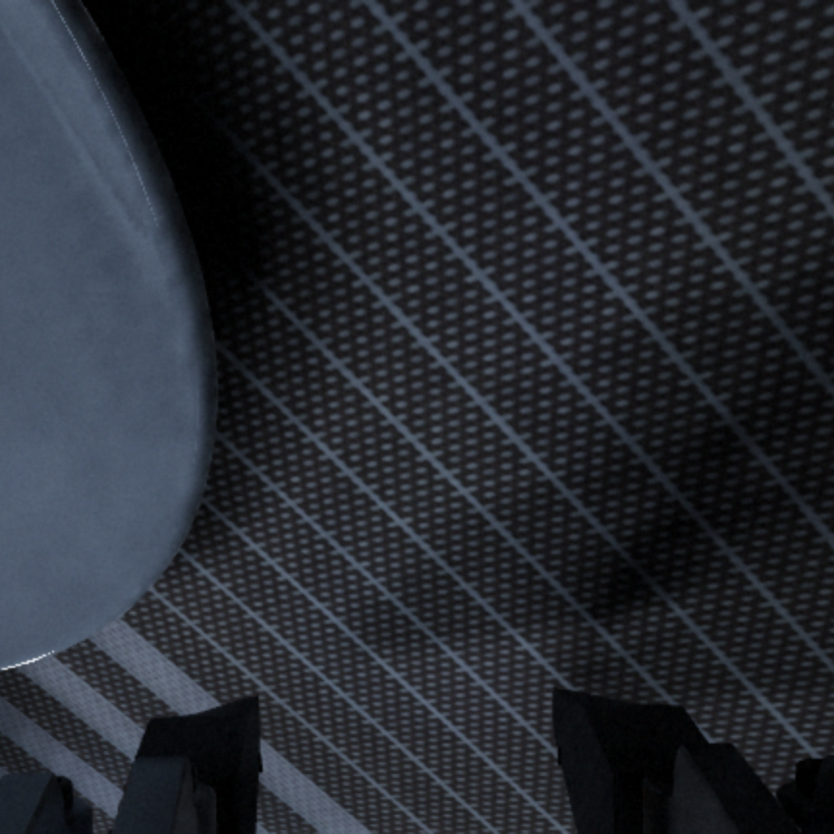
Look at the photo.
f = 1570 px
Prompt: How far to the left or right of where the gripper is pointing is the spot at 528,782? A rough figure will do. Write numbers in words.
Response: Two centimetres right.

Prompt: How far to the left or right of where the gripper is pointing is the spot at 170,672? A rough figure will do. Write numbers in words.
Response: Four centimetres left.

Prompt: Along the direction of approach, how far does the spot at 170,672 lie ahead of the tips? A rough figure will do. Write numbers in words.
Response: Three centimetres.

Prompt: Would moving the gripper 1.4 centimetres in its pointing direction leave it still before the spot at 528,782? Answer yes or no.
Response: Yes.

